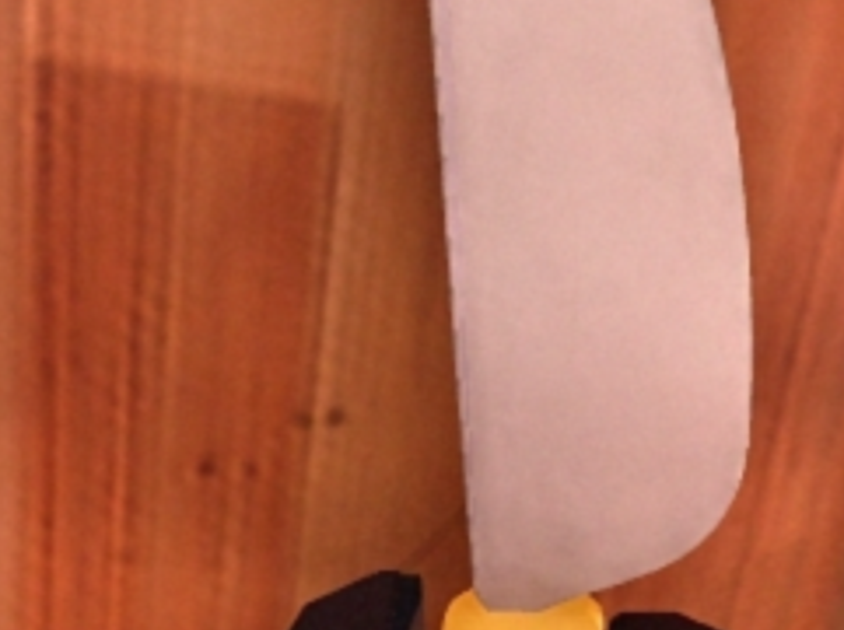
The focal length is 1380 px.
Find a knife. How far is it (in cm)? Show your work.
Pixel: (600, 71)
Endpoints: (448, 262), (749, 261)
Size in pixels = √((749 − 448)² + (262 − 261)²) = 301 px
Physical size ≈ 2.4 cm
Distance from the camera = focal length × physical size / size in pixels = 1380 × 2.4 / 301 = 11.0 cm
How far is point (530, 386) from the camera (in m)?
0.11
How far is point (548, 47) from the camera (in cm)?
10.3
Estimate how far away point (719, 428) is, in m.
0.11
